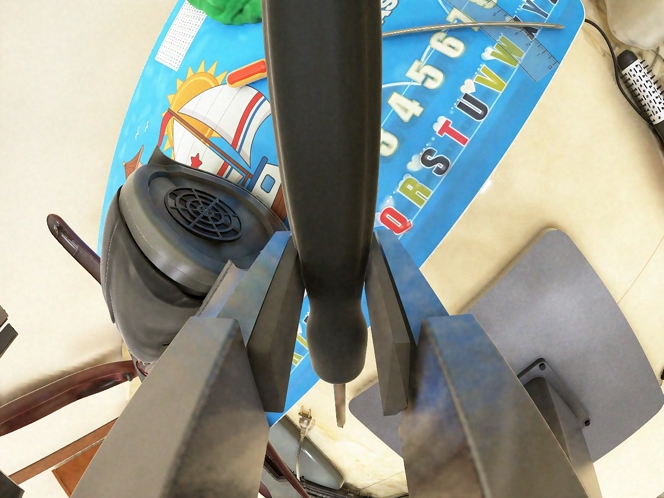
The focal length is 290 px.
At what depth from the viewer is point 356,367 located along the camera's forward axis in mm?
85

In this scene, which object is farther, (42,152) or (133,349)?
(42,152)

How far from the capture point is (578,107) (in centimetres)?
29.2

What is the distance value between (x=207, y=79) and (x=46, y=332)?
0.704m

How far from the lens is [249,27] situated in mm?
201

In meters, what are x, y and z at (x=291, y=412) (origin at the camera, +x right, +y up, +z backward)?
(-0.095, -0.385, -0.610)

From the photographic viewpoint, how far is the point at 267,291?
4.8cm

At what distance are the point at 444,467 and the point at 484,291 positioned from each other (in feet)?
1.404

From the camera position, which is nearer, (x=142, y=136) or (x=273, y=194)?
(x=273, y=194)

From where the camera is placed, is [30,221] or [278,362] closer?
[278,362]

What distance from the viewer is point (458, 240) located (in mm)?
410

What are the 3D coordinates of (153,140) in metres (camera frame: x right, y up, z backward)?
(-0.202, 0.123, -0.273)

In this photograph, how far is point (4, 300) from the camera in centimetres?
30.3

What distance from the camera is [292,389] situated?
24.2 cm

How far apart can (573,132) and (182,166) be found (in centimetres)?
49.4

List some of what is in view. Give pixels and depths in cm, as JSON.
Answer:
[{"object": "black cable", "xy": [628, 100], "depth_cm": 24.2}, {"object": "power cord", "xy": [304, 416], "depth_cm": 57.3}, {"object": "clear plastic ruler", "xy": [531, 53], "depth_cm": 12.3}, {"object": "black handled screwdriver", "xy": [322, 178], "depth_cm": 4.7}, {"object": "long red yellow screwdriver", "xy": [482, 23], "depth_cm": 12.8}]

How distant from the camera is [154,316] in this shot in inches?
4.94

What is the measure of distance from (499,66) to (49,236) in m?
0.664
